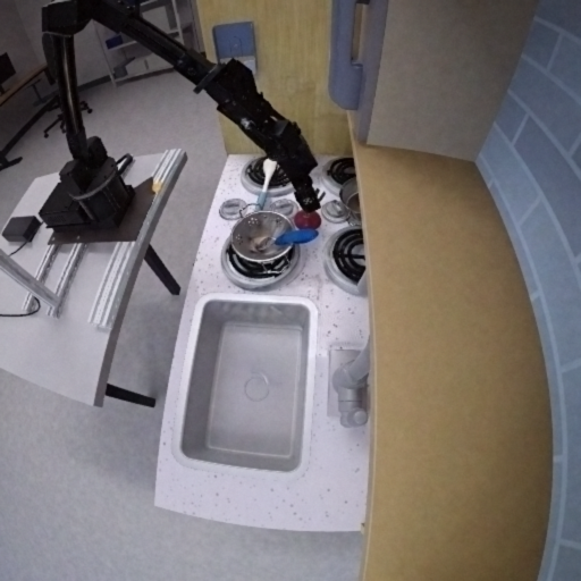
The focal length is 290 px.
As far as I can tell, the silver colander seen at (242, 227) is 44 centimetres from the camera.
Going straight from the spot at (353, 370) to the microwave door seen at (360, 90) covers 27 centimetres.
From the lens, the tap lever seen at (356, 415) is about 26 centimetres away.
Checking the spot at (353, 370) against the blue handled spoon seen at (295, 237), the farther from the camera turns out to be the blue handled spoon seen at (295, 237).
